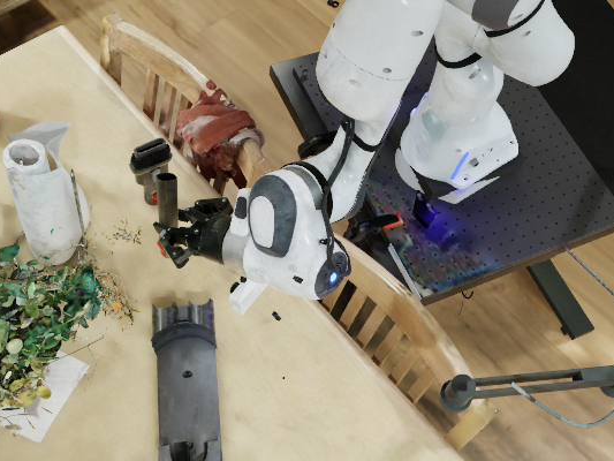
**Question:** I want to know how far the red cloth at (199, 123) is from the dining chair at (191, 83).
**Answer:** Roughly 0.10 metres in a straight line.

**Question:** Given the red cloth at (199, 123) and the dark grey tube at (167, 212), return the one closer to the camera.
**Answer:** The dark grey tube is nearer the lens.

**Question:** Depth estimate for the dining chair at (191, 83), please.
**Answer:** Close to 1.54 metres.

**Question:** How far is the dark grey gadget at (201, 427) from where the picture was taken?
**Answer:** Approximately 1.31 metres.

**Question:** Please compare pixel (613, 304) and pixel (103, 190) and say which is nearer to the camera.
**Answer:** pixel (103, 190)

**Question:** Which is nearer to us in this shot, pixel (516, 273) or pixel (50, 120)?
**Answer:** Pixel (50, 120), by the look of it.

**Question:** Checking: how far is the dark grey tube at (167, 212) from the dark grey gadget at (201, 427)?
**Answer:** Around 0.34 metres, point to point.

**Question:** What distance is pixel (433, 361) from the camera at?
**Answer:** About 1.36 metres.

